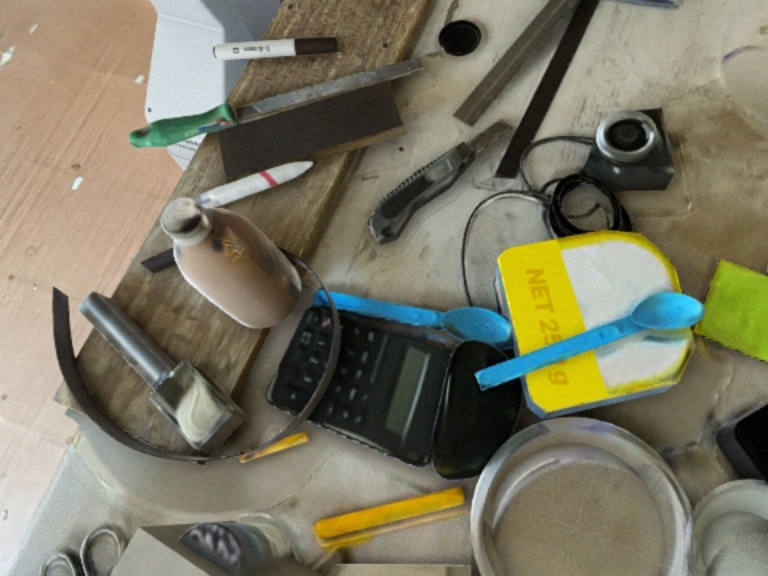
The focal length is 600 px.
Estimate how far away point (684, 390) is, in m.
0.497
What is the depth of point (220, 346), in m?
0.538
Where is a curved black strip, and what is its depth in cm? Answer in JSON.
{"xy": [66, 338], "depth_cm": 54.5}
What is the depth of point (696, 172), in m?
0.567
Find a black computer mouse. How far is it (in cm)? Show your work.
Pixel: (470, 408)
Opposite edges: (438, 404), (517, 422)
Span in the image = √((517 - 438)² + (422 - 404)²) = 81 px
Physical span ≈ 6.4 cm
Depth = focal length · physical span / span in the image = 600 · 6.4 / 81 = 47.4 cm
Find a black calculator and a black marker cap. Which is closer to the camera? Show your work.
Black calculator: at (371, 408), depth ≈ 50.1 cm
Black marker cap: at (330, 46), depth ≈ 63.2 cm
Depths: 50.1 < 63.2
Answer: black calculator
